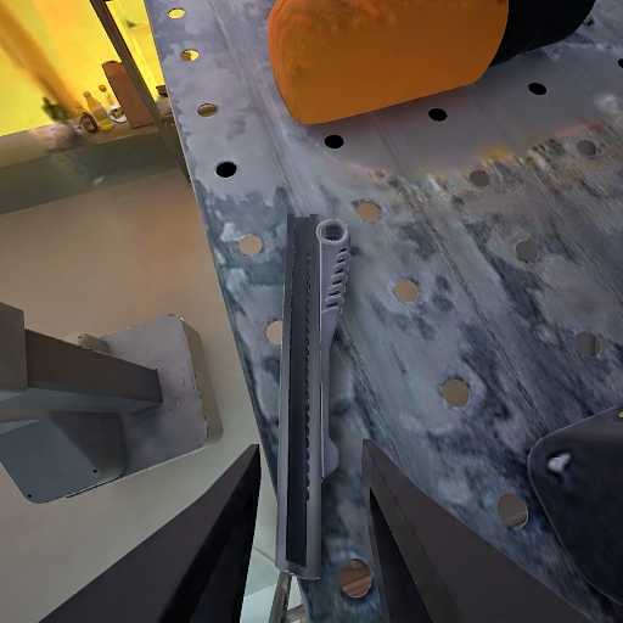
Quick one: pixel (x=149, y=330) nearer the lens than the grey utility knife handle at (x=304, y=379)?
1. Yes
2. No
2.

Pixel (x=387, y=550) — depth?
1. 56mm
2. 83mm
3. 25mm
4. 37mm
2.

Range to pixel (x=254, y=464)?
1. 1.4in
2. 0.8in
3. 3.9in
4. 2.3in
3.

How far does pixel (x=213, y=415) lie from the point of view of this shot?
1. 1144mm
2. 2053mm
1.

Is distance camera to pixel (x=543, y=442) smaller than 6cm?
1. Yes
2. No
2.

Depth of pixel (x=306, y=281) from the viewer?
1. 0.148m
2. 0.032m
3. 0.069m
1.

